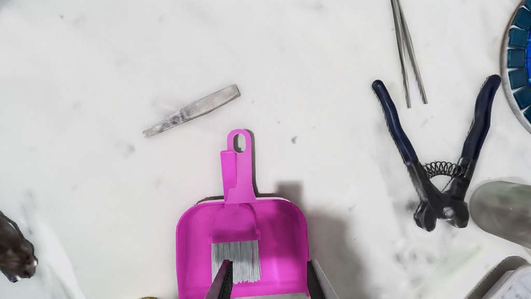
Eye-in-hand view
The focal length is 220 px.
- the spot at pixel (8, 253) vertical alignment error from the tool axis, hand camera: up 3 mm
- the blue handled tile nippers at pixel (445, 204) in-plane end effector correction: right 186 mm; up 41 mm
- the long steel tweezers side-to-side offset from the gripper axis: right 135 mm
